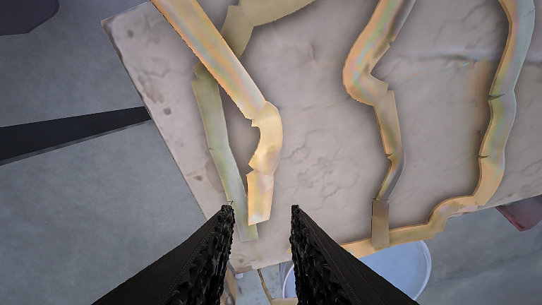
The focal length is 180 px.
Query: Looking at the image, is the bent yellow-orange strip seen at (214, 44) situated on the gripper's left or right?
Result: Left
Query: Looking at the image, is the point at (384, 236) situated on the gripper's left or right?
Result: Right
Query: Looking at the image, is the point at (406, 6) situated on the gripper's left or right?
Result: Right
